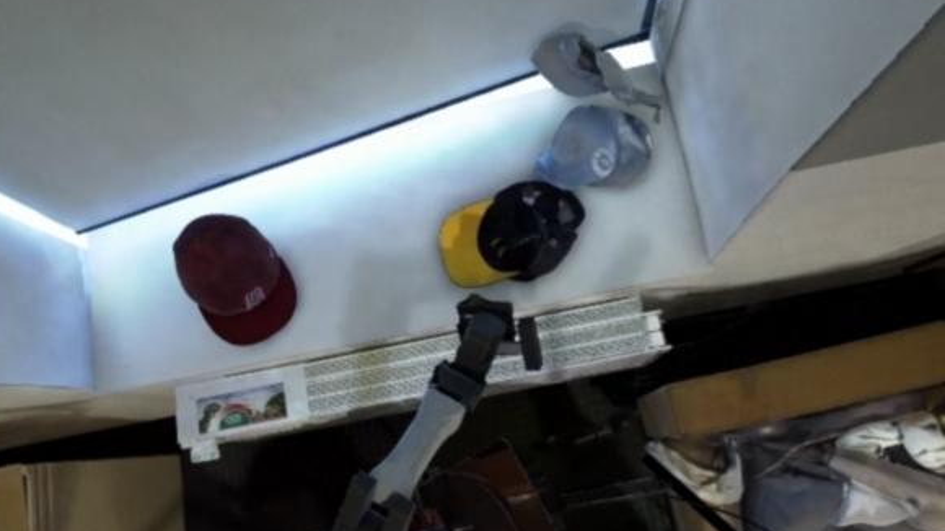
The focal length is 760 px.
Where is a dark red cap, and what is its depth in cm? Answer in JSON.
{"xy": [215, 263], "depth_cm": 135.9}
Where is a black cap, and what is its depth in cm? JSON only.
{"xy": [478, 254], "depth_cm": 149.1}
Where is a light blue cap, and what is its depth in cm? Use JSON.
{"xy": [592, 140], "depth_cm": 144.1}
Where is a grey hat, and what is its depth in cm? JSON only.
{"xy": [575, 77], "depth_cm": 147.6}
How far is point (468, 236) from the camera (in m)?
1.50
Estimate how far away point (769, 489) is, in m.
1.55
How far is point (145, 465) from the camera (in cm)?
210.6
